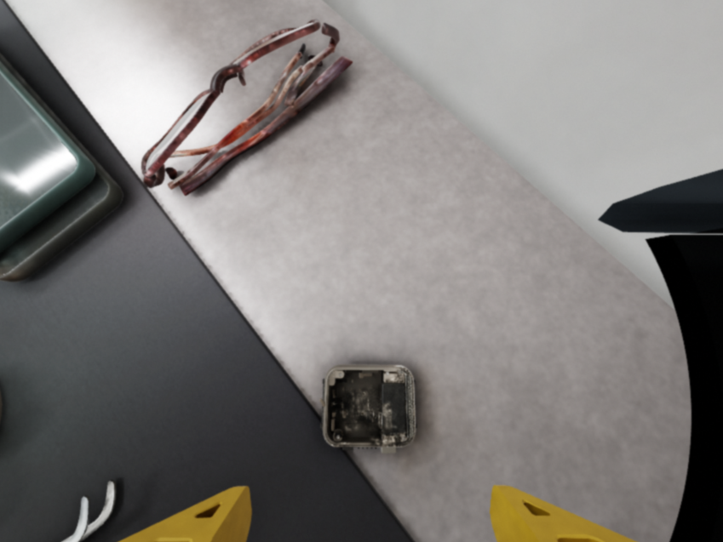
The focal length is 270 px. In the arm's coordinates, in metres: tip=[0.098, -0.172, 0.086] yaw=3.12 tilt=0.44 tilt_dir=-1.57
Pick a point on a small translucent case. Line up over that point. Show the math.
Small translucent case: pixel (386, 422)
Where the gripper would land: (368, 443)
Offset right in the picture: about 0.009 m
Offset up in the picture: about 0.008 m
Picture right, in the arm's axes = (cos(yaw), sin(yaw)) = (cos(3.12), sin(3.12)) = (-1.000, 0.022)
Picture up, in the arm's axes = (-sin(yaw), cos(yaw)) = (-0.022, -1.000)
Move = offset right * picture right + offset up * picture up = 0.009 * (-1.000, 0.022) + 0.008 * (-0.022, -1.000) = (-0.009, -0.008) m
New position = tip + move = (0.098, -0.172) + (-0.009, -0.008) = (0.089, -0.180) m
Length of the move = sqrt((-0.009)^2 + (-0.008)^2) = 0.012 m
Already lined up (within 0.02 m)? 0.012 < 0.02, so yes
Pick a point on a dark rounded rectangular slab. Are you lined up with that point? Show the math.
Dark rounded rectangular slab: pixel (100, 191)
Where the gripper would land: (368, 443)
Offset right in the picture: about -0.152 m
Offset up in the picture: about 0.129 m
Picture right, in the arm's axes = (cos(yaw), sin(yaw)) = (cos(3.12), sin(3.12)) = (-1.000, 0.022)
Picture up, in the arm's axes = (-sin(yaw), cos(yaw)) = (-0.022, -1.000)
Move = offset right * picture right + offset up * picture up = -0.152 * (-1.000, 0.022) + 0.129 * (-0.022, -1.000) = (0.149, -0.132) m
New position = tip + move = (0.098, -0.172) + (0.149, -0.132) = (0.247, -0.304) m
Length of the move = sqrt(0.149^2 + (-0.132)^2) = 0.199 m
Lined up (within 0.02 m)? 0.199 >= 0.02, so no
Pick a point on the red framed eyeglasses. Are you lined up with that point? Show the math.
Red framed eyeglasses: pixel (176, 132)
Where the gripper would land: (368, 443)
Offset right in the picture: about -0.102 m
Offset up in the picture: about 0.156 m
Picture right, in the arm's axes = (cos(yaw), sin(yaw)) = (cos(3.12), sin(3.12)) = (-1.000, 0.022)
Picture up, in the arm's axes = (-sin(yaw), cos(yaw)) = (-0.022, -1.000)
Move = offset right * picture right + offset up * picture up = -0.102 * (-1.000, 0.022) + 0.156 * (-0.022, -1.000) = (0.099, -0.158) m
New position = tip + move = (0.098, -0.172) + (0.099, -0.158) = (0.197, -0.330) m
Length of the move = sqrt(0.099^2 + (-0.158)^2) = 0.186 m
Lined up (within 0.02 m)? 0.186 >= 0.02, so no
